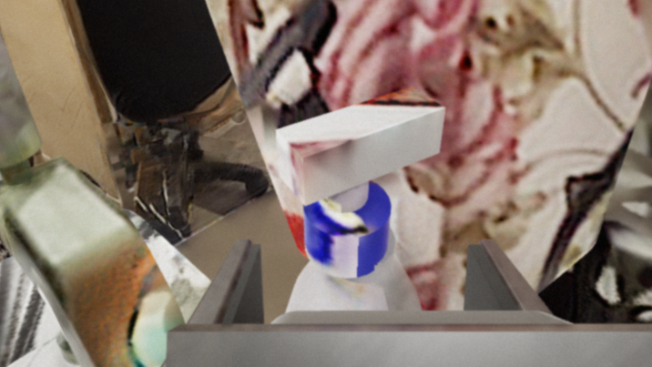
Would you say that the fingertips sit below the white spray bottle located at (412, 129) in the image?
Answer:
Yes.
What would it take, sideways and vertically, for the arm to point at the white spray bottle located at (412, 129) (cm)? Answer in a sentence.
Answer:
You'd go 1.5 centimetres to the right and 3.8 centimetres up.
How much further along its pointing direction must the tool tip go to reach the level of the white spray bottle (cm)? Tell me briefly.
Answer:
Still 2.9 centimetres.
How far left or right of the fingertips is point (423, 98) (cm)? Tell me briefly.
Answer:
About 2.0 centimetres to the right.
